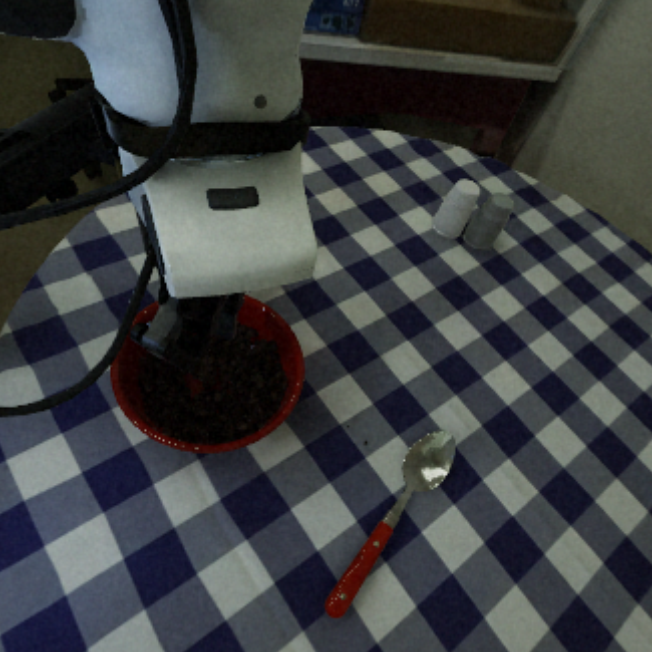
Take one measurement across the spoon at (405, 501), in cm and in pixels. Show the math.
Physical size: about 18.6 cm
Edges: (342, 615), (445, 431)
Size in pixels = sqrt((445 - 342)^2 + (615 - 431)^2) = 211 px
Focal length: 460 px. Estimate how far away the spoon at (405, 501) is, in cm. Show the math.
Distance = focal length * physical size / size in pixels = 460 * 18.6 / 211 = 40.5 cm
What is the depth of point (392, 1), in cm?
84.7
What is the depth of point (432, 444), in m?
0.445
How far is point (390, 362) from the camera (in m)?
0.504
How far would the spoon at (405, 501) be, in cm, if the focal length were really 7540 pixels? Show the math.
Distance = focal length * physical size / size in pixels = 7540 * 18.6 / 211 = 664.7 cm
